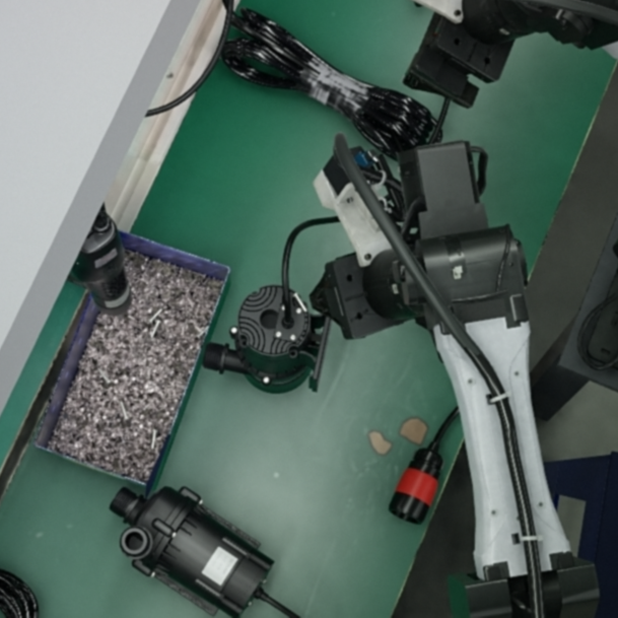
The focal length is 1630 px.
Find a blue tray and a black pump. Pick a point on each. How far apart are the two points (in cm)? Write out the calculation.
Blue tray: pixel (76, 353), depth ≈ 159.5 cm
Black pump: pixel (175, 540), depth ≈ 149.6 cm
Offset in the image plane ≈ 19.4 cm
Depth offset = 159.5 - 149.6 = 9.9 cm
Distance = sqrt(offset in the image plane^2 + depth offset^2) = sqrt(19.4^2 + 9.9^2) = 21.8 cm
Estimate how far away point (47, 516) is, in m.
1.585
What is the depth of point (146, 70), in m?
0.503
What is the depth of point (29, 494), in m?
1.590
